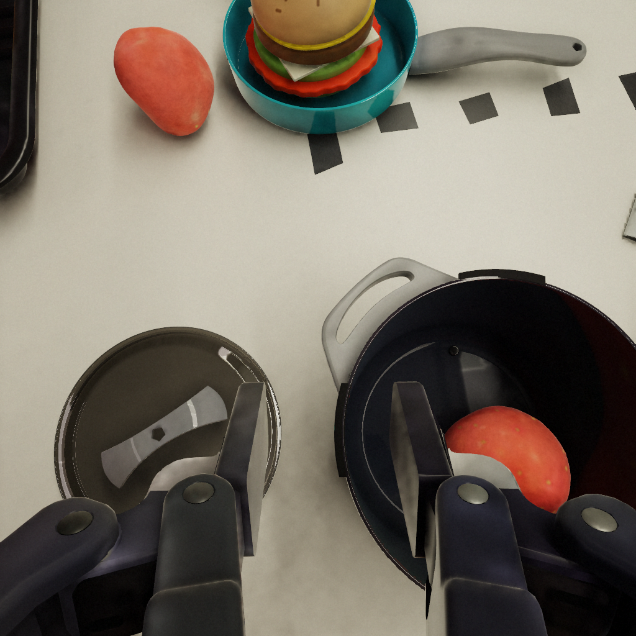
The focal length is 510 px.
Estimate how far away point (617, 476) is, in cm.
19.5
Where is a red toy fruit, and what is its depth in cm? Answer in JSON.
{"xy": [171, 90], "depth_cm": 27.0}
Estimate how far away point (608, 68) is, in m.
0.317
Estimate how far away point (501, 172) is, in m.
0.296
